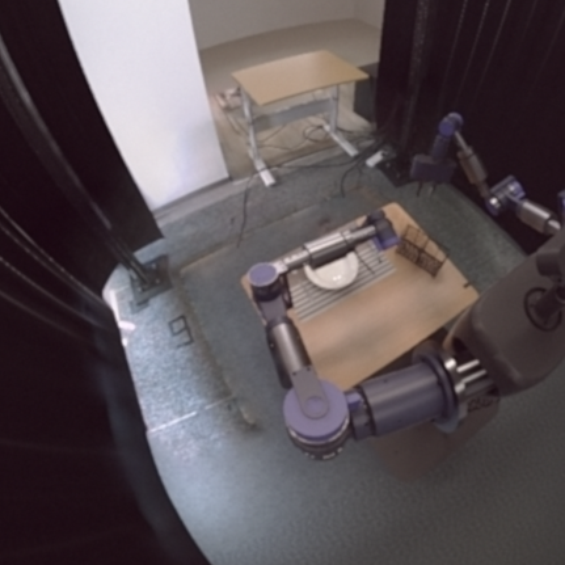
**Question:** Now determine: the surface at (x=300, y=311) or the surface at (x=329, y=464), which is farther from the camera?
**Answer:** The surface at (x=329, y=464), I'd say.

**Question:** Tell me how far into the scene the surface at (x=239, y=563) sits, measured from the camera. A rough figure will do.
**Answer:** It's roughly 125 centimetres from the lens.

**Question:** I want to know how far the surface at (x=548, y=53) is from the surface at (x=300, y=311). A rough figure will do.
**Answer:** Estimated: 187 centimetres.

